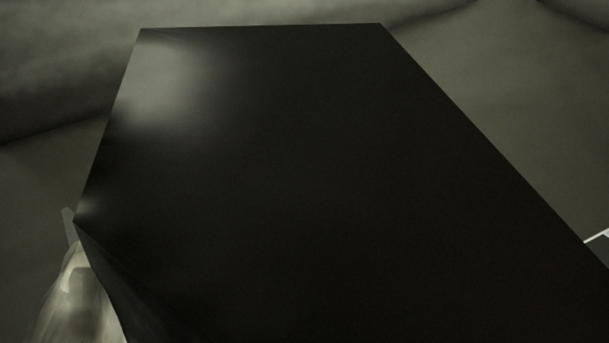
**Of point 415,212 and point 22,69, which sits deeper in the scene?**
point 22,69

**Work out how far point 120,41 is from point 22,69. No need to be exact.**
5 cm

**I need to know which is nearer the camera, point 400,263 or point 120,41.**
point 400,263

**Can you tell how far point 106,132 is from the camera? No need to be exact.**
11 cm

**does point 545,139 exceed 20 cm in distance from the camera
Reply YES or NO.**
YES

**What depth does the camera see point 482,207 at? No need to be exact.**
9 cm

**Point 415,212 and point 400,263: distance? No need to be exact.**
1 cm

